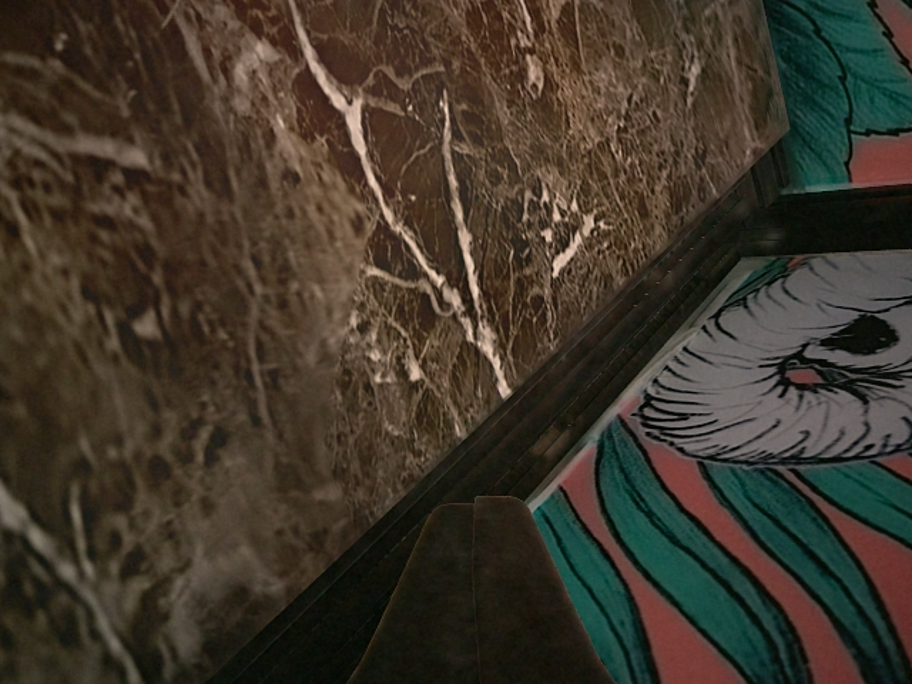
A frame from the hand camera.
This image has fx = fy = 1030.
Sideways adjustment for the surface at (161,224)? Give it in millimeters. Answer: Left by 82 millimeters
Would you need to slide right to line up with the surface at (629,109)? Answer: Yes
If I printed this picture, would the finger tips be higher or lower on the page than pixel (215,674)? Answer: Higher
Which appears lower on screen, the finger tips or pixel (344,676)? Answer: Pixel (344,676)
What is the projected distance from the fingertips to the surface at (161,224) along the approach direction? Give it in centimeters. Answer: 18 centimeters
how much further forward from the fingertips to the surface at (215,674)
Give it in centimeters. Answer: 13 centimeters
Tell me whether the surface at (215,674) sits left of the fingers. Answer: Yes
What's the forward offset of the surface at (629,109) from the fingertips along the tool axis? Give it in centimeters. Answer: 37 centimeters
